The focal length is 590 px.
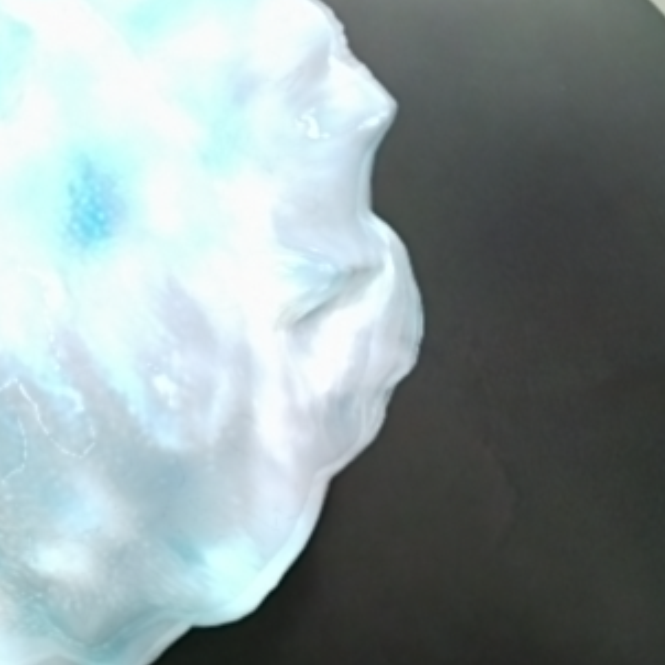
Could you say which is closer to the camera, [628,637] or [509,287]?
[628,637]

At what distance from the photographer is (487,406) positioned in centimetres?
16.4

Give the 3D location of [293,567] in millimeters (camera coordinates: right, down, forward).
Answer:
(-8, 58, 138)

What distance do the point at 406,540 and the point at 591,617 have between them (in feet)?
0.194

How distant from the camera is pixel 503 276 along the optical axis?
185 millimetres

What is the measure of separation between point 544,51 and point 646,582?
0.757ft

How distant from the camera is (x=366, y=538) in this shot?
0.143 metres

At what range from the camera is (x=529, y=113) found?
224 mm

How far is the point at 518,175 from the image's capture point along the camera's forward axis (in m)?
0.206

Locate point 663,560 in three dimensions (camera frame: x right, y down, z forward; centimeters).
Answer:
(9.9, 7.1, 14.9)

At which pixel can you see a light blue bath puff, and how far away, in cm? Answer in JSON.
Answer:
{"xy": [115, 377], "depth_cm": 5.6}

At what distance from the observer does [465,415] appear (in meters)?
0.162

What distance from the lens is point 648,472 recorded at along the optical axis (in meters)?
0.161

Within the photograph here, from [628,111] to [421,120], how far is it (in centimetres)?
11.1

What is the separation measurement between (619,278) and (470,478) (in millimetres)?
94

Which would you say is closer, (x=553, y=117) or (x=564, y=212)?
(x=564, y=212)

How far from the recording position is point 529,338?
6.92 inches
